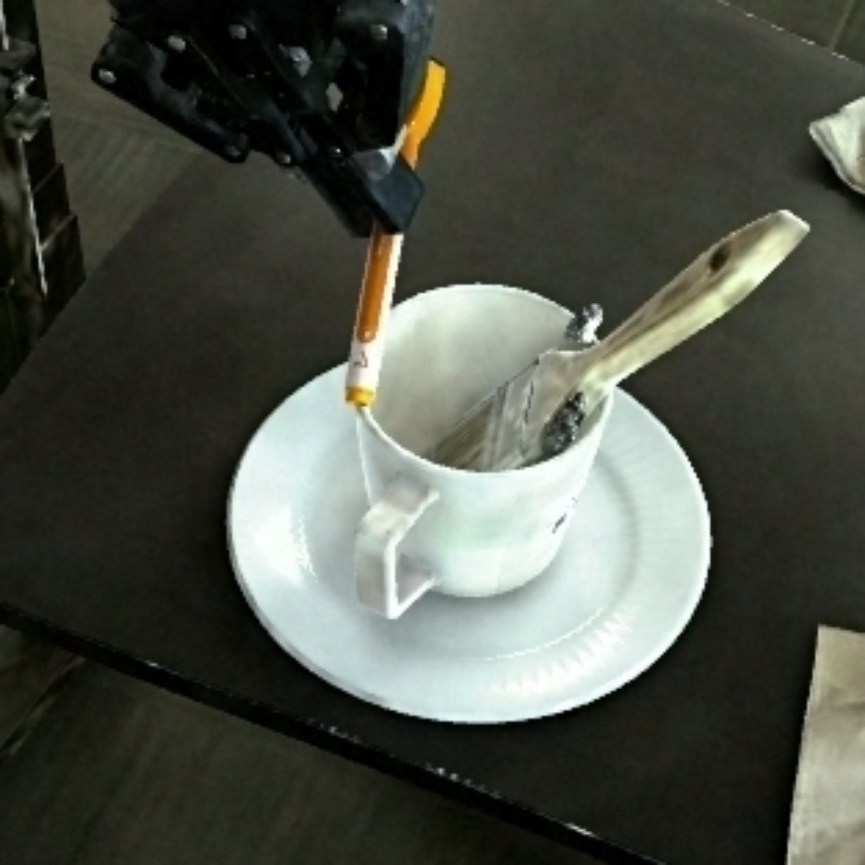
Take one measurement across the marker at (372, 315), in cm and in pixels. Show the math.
Physical span ≈ 5.9 cm
Opposite edges: (356, 405), (387, 235)
Apparent span = √((387 - 356)² + (405 - 235)²) = 173 px
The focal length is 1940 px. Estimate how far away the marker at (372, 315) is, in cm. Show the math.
Distance = focal length · physical span / apparent span = 1940 · 5.9 / 173 = 66.2 cm
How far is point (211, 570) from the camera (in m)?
0.776
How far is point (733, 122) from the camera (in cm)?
91.7
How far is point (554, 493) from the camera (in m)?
0.699
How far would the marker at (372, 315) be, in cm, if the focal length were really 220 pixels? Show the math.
Distance = focal length · physical span / apparent span = 220 · 5.9 / 173 = 7.5 cm
